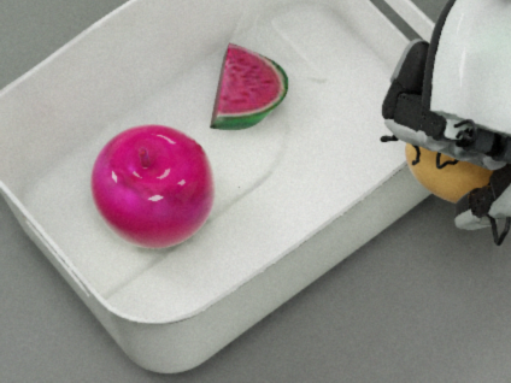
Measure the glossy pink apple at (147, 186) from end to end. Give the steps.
True size ~ 7.9 cm
Edges: (90, 186), (215, 186)
Apparent size = 215 - 90 = 125 px
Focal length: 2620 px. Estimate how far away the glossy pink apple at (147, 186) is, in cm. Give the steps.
Depth = focal length * true size / apparent size = 2620 * 7.9 / 125 = 165.6 cm
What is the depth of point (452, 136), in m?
1.449
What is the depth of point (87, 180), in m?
1.731
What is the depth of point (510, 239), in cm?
170.0
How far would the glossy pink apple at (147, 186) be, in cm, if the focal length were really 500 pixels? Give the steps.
Depth = focal length * true size / apparent size = 500 * 7.9 / 125 = 31.6 cm
